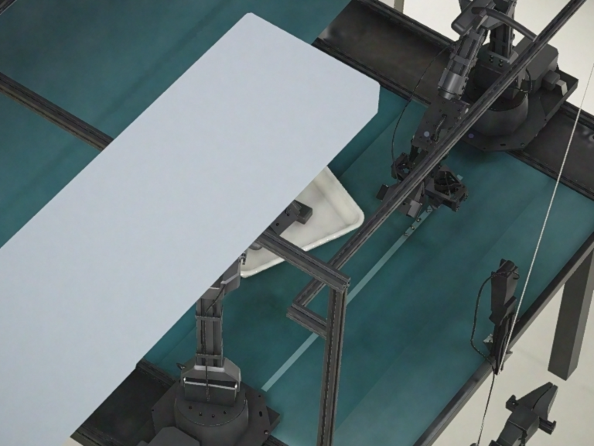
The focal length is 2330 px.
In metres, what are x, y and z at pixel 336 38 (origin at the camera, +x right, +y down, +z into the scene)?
(0.083, -0.383, 4.838)

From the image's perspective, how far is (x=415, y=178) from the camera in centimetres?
365.7

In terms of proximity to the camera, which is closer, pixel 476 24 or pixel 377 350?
pixel 476 24

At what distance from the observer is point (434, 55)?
481.7cm

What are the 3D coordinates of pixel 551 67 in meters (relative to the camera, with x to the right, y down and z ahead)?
(0.515, -0.313, 4.715)

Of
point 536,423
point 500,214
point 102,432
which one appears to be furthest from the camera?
point 500,214

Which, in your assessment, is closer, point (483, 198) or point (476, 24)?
point (476, 24)

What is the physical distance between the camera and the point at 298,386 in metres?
4.270

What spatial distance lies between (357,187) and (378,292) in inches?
10.22

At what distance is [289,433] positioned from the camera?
4205 mm

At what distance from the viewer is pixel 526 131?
4.634 metres

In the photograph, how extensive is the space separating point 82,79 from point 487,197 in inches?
37.11

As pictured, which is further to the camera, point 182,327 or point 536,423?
point 182,327

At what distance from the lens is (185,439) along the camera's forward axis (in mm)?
4086

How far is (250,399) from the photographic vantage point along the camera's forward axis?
4.199 metres

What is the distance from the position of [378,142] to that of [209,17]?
506 mm

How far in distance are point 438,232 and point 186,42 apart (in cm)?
63.0

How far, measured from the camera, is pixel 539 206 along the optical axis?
14.964ft

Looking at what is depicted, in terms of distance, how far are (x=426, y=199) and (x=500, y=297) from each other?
42.2 cm

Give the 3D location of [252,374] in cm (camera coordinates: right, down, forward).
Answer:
(-8.2, 27.8, 428.4)

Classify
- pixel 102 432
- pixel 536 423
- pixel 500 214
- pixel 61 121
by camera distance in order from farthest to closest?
pixel 500 214 > pixel 102 432 > pixel 536 423 > pixel 61 121

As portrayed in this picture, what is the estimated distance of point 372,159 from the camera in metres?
4.624

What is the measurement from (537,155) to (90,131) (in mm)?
1376
